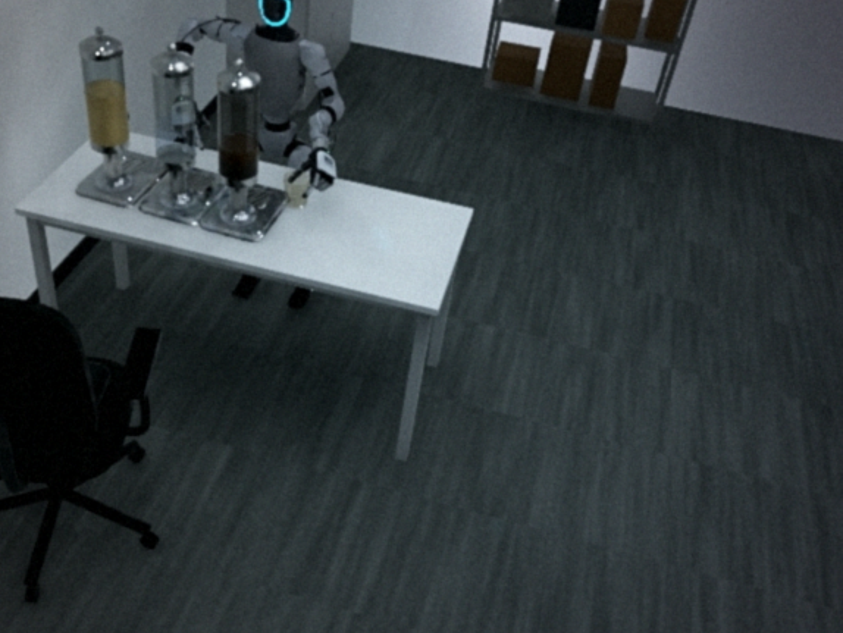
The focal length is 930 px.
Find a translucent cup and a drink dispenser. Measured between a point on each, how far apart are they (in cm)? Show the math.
Translucent cup: pixel (294, 197), depth ≈ 304.4 cm
Drink dispenser: pixel (171, 118), depth ≈ 282.3 cm
Gap across the image ≈ 41.0 cm
Depth gap = 304.4 - 282.3 = 22.1 cm
Distance = √(gap across the image² + depth gap²) = √(41.0² + 22.1²) = 46.6 cm
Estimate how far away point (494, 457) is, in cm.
333.3
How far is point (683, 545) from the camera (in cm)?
311.1
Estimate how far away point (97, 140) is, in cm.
295.7
